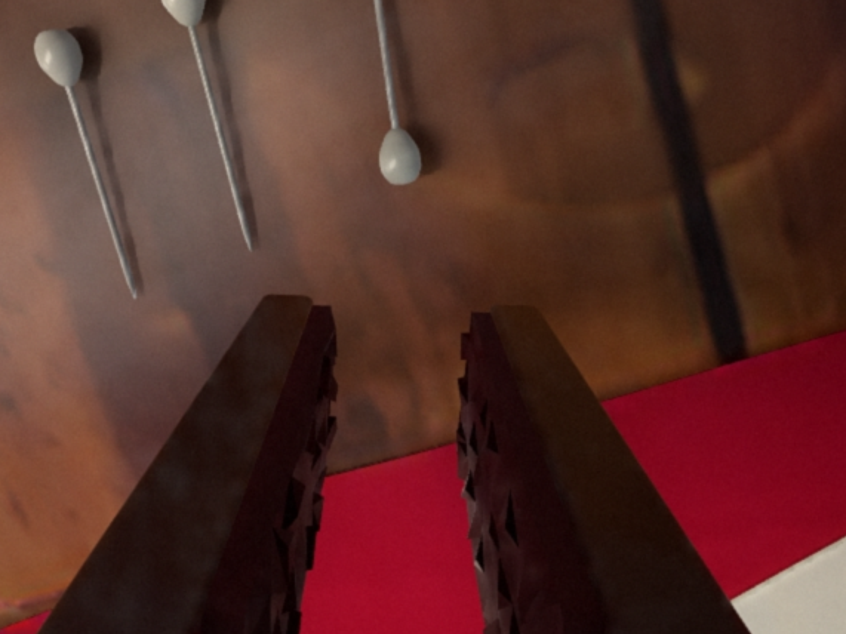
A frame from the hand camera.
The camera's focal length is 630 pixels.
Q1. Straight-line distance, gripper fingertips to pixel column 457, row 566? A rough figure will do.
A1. 6 cm.

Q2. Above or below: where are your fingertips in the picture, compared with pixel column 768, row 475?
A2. Above.

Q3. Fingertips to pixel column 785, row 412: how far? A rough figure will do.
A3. 6 cm.

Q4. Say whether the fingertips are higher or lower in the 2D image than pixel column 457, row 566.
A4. Higher.

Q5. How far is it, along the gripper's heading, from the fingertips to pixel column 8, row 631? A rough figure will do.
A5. 3 cm.

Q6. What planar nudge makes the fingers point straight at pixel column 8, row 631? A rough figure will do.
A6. 7 cm to the left; 7 cm down.

